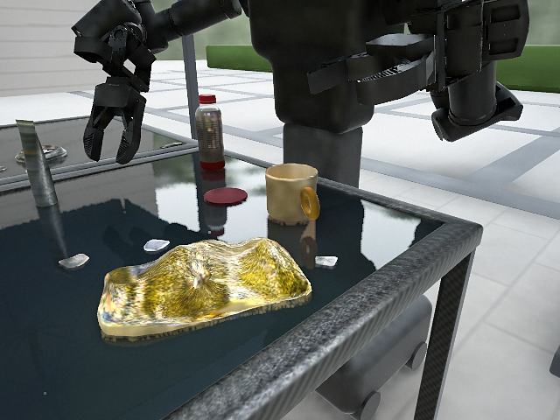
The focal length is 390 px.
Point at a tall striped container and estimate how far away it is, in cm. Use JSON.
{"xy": [42, 192], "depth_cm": 72.2}
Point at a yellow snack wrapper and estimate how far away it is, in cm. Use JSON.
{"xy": [171, 279], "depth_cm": 47.2}
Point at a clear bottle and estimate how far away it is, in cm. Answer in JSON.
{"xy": [207, 130], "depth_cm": 88.5}
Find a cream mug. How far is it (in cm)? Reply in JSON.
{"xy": [293, 204], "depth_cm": 64.3}
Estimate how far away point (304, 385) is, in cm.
36.4
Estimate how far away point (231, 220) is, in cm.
67.4
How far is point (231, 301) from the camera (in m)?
0.449
